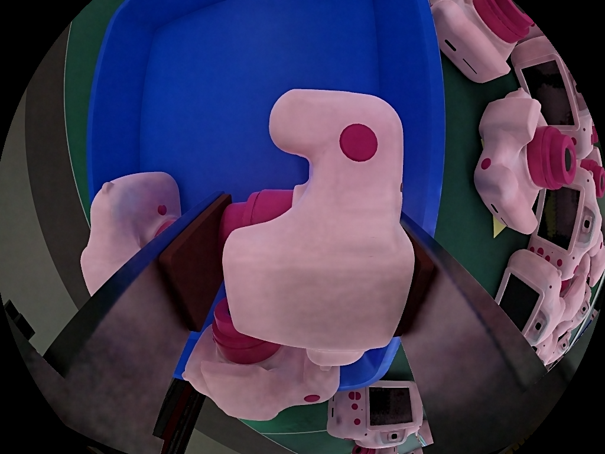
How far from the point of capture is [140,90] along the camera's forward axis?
0.08m

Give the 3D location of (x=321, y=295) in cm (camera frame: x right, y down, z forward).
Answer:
(0.3, 1.2, 3.5)

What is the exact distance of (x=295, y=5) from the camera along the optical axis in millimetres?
69

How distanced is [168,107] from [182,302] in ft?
0.35

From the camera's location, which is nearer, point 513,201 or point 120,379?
point 120,379

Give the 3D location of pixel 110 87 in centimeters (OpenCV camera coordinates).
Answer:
(-10.3, -7.5, 6.3)

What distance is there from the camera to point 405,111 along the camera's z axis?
71mm

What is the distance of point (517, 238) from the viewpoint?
0.343 feet

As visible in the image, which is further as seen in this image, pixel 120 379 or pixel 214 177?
pixel 214 177

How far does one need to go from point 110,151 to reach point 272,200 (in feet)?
0.33

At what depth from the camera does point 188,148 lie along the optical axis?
0.311 feet

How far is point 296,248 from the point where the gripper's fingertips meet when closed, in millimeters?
40

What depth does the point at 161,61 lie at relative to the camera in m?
0.08

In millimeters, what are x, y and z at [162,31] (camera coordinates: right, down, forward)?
(-87, -122, 71)

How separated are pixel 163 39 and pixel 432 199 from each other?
0.551 feet

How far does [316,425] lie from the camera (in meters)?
0.18

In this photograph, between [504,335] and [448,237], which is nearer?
[504,335]

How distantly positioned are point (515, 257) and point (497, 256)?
0.053ft

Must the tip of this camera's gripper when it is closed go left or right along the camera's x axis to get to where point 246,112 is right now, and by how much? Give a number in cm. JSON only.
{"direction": "left", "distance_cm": 2.5}

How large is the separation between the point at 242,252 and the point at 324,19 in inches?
4.65

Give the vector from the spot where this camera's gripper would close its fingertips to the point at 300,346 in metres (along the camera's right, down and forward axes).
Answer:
(0.001, 0.026, -0.037)

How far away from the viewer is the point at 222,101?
88 millimetres

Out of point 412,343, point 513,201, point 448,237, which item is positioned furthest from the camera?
point 448,237

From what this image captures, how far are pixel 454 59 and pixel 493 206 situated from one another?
3.33 inches

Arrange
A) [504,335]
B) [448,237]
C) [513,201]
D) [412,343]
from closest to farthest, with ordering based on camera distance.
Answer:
[504,335]
[412,343]
[513,201]
[448,237]

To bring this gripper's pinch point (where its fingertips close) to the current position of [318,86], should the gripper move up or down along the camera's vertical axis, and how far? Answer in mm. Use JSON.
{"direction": "up", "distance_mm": 65}

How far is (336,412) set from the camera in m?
0.11
